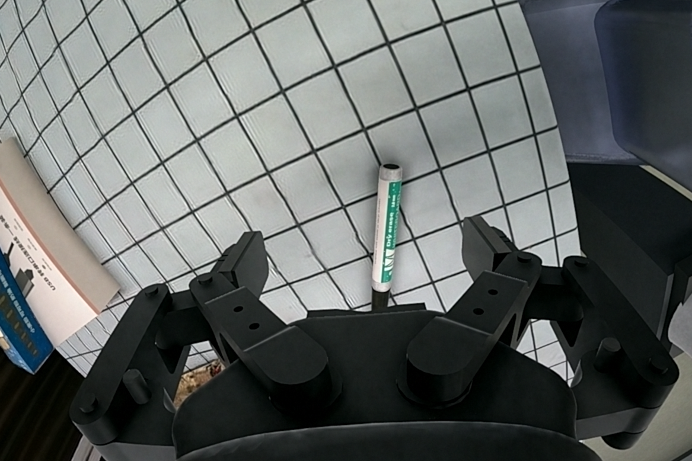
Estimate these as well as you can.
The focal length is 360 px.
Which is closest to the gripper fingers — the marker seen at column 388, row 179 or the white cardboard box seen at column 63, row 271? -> marker
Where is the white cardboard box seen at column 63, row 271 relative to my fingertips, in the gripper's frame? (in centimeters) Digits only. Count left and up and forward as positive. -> (+28.7, -6.6, +8.3)
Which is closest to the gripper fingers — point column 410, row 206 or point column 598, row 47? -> point column 410, row 206
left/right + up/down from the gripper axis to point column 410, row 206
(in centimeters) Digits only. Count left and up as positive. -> (-3.7, -2.5)
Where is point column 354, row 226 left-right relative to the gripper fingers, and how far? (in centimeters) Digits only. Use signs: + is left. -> +0.6
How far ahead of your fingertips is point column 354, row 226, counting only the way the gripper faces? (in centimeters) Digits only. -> 11.3
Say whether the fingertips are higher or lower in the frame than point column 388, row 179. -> lower
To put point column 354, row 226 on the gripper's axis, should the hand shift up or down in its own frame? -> down
